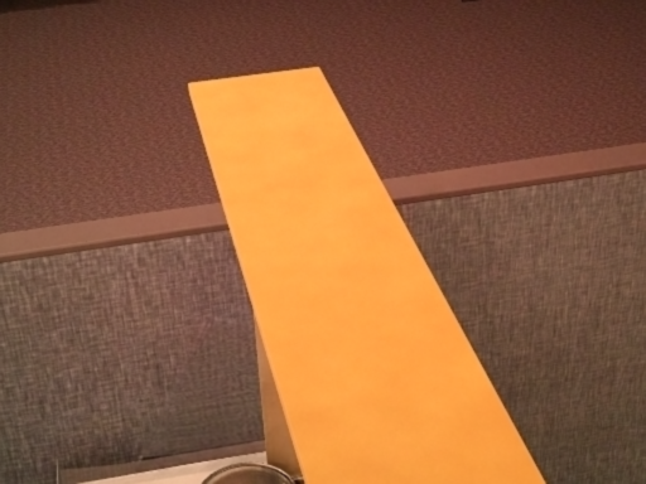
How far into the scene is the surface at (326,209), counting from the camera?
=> approximately 2.7 feet
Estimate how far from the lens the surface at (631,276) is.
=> approximately 4.5 feet
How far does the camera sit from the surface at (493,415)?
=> approximately 2.1 feet
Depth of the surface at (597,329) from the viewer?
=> approximately 4.5 feet
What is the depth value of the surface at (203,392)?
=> approximately 4.3 feet
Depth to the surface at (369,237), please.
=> approximately 2.6 feet
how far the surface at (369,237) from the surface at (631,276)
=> approximately 2.1 feet
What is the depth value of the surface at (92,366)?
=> approximately 4.2 feet
